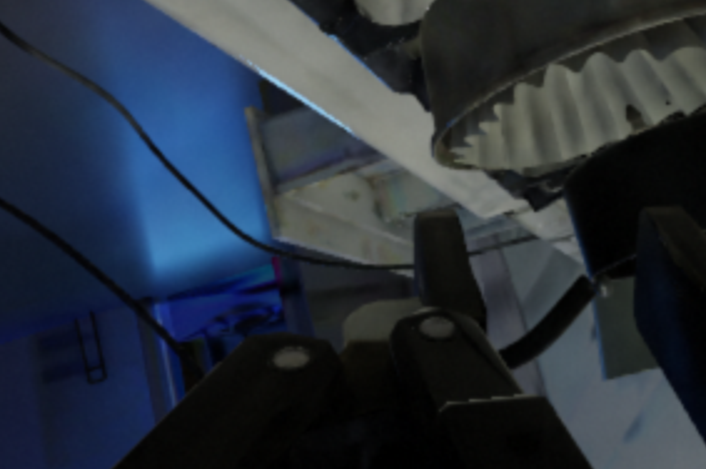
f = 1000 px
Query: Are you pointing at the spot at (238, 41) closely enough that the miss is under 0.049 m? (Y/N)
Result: N
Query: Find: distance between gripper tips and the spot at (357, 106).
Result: approx. 0.44 m
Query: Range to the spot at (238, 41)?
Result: approx. 0.47 m
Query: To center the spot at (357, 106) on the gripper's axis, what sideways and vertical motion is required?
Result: 0.02 m left, then 0.10 m down
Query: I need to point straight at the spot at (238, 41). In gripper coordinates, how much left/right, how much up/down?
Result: 0.08 m left, then 0.03 m down
